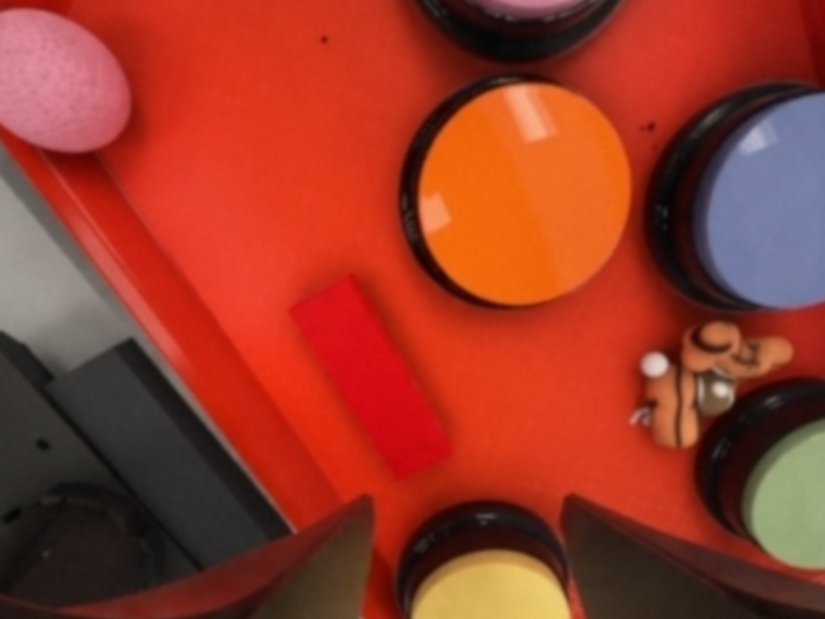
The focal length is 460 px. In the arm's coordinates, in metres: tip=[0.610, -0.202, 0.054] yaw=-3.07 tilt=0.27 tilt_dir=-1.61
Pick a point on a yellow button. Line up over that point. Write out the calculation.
Yellow button: at (498, 595)
Where the gripper would land: (452, 376)
Gap right in the picture: about 0.018 m
Gap up in the picture: about -0.084 m
Picture right, in the arm's axes = (cos(yaw), sin(yaw)) = (cos(-3.07), sin(-3.07)) = (-0.997, -0.072)
Picture up, in the arm's axes = (-sin(yaw), cos(yaw)) = (0.072, -0.997)
Move = gap right * picture right + gap up * picture up = 0.018 * (-0.997, -0.072) + (-0.084) * (0.072, -0.997) = (-0.024, 0.082) m
Target = tip + move = (0.610, -0.202) + (-0.024, 0.082) = (0.586, -0.120) m
Length of the move = sqrt((-0.024)^2 + 0.082^2) = 0.085 m
Lined up before moving (within 0.02 m)? 0.085 >= 0.02, so no
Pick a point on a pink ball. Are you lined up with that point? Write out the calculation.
Pink ball: at (73, 75)
Where the gripper would land: (452, 376)
Gap right in the picture: about -0.115 m
Gap up in the picture: about 0.113 m
Picture right, in the arm's axes = (cos(yaw), sin(yaw)) = (cos(-3.07), sin(-3.07)) = (-0.997, -0.072)
Picture up, in the arm's axes = (-sin(yaw), cos(yaw)) = (0.072, -0.997)
Move = gap right * picture right + gap up * picture up = -0.115 * (-0.997, -0.072) + 0.113 * (0.072, -0.997) = (0.123, -0.104) m
Target = tip + move = (0.610, -0.202) + (0.123, -0.104) = (0.733, -0.306) m
Length of the move = sqrt(0.123^2 + (-0.104)^2) = 0.161 m
Lined up (within 0.02 m)? 0.161 >= 0.02, so no
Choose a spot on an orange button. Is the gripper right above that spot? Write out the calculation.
Orange button: at (557, 199)
Where the gripper would land: (452, 376)
Gap right in the picture: about 0.032 m
Gap up in the picture: about 0.077 m
Picture right, in the arm's axes = (cos(yaw), sin(yaw)) = (cos(-3.07), sin(-3.07)) = (-0.997, -0.072)
Picture up, in the arm's axes = (-sin(yaw), cos(yaw)) = (0.072, -0.997)
Move = gap right * picture right + gap up * picture up = 0.032 * (-0.997, -0.072) + 0.077 * (0.072, -0.997) = (-0.026, -0.079) m
Target = tip + move = (0.610, -0.202) + (-0.026, -0.079) = (0.584, -0.281) m
Length of the move = sqrt((-0.026)^2 + (-0.079)^2) = 0.083 m
Lined up (within 0.02 m)? 0.083 >= 0.02, so no
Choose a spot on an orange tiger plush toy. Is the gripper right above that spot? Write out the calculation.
Orange tiger plush toy: at (674, 408)
Where the gripper would land: (452, 376)
Gap right in the picture: about 0.093 m
Gap up in the picture: about -0.008 m
Picture right, in the arm's axes = (cos(yaw), sin(yaw)) = (cos(-3.07), sin(-3.07)) = (-0.997, -0.072)
Picture up, in the arm's axes = (-sin(yaw), cos(yaw)) = (0.072, -0.997)
Move = gap right * picture right + gap up * picture up = 0.093 * (-0.997, -0.072) + (-0.008) * (0.072, -0.997) = (-0.093, 0.001) m
Target = tip + move = (0.610, -0.202) + (-0.093, 0.001) = (0.517, -0.201) m
Length of the move = sqrt((-0.093)^2 + 0.001^2) = 0.093 m
Lined up (within 0.02 m)? 0.093 >= 0.02, so no
